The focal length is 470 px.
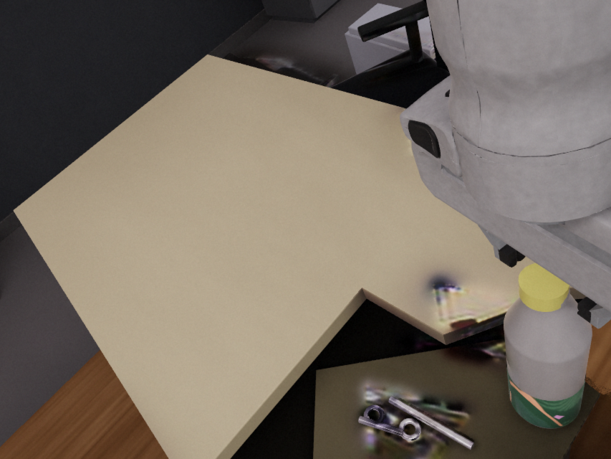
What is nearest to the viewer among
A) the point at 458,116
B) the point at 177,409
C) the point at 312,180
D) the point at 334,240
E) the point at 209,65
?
the point at 458,116

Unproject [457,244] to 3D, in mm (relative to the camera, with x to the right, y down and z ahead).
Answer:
(183, 18, 582)

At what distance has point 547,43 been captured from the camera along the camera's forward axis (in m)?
0.17

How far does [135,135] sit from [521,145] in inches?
38.88

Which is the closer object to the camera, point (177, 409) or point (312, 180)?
point (177, 409)

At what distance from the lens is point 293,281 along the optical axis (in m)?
0.63

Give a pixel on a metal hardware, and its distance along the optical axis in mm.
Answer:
(379,423), 520 mm

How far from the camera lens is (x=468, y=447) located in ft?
1.57

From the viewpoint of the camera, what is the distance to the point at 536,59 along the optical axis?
17.7 cm

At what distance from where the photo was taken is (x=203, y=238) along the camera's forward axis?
2.449 feet

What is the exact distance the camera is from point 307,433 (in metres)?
0.56

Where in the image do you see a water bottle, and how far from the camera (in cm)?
[544, 384], 39.8 cm

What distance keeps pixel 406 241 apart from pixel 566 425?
25.6cm

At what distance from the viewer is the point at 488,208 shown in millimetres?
258

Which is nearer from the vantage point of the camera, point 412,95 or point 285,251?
point 285,251

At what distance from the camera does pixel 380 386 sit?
556 mm

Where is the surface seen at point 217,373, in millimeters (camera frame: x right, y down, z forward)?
(-107, 174, 572)

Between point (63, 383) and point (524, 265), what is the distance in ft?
5.28

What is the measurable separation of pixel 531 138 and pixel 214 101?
91.3 centimetres
